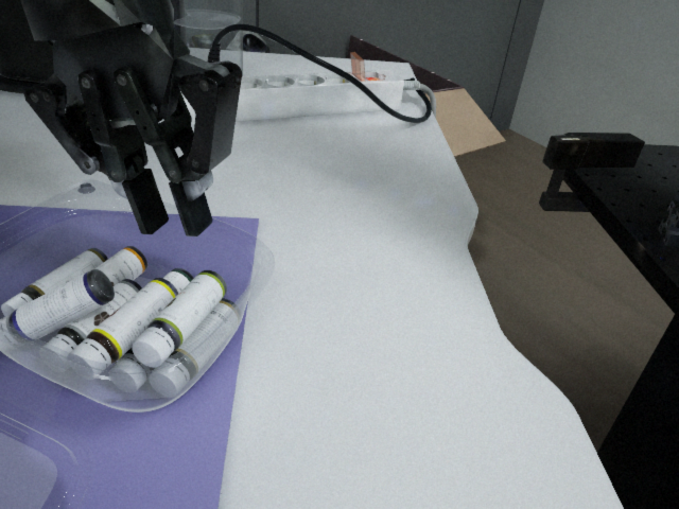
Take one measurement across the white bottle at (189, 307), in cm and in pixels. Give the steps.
True span: about 2.3 cm
Edge pixels: (177, 295), (202, 321)
Span in the image = sqrt((202 - 177)^2 + (321 - 295)^2) = 36 px
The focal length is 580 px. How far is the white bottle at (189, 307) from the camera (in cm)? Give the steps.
Depth = focal length * true span / span in the image = 580 * 2.3 / 36 = 37.1 cm
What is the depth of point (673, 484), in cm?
52.8
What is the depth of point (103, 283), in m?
0.376
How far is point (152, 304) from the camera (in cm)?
37.2
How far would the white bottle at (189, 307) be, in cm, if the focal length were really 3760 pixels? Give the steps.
Depth = focal length * true span / span in the image = 3760 * 2.3 / 36 = 240.2 cm
